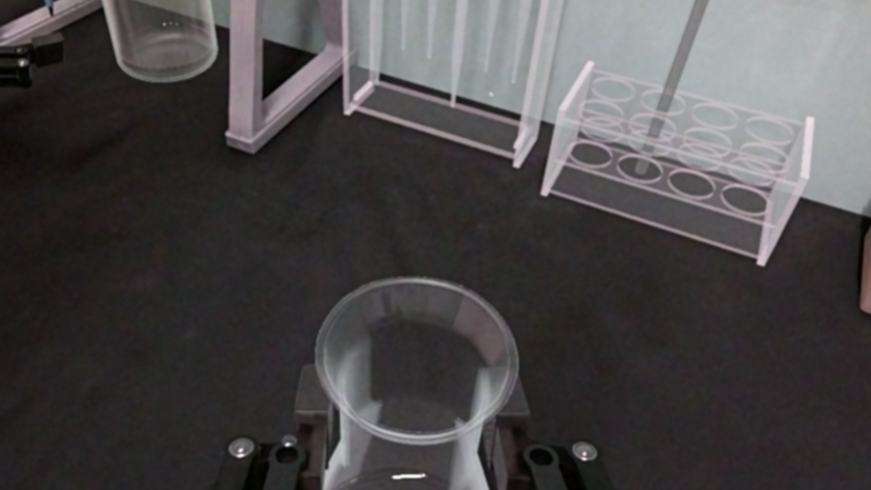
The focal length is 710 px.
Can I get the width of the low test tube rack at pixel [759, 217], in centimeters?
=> Approximately 10 cm.
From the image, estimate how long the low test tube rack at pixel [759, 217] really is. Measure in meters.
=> Approximately 0.16 m.
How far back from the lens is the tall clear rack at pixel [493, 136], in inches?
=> Approximately 22 in.
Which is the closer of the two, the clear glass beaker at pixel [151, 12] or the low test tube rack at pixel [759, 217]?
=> The low test tube rack.
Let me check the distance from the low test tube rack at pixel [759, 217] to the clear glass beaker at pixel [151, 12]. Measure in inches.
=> Approximately 19 in.
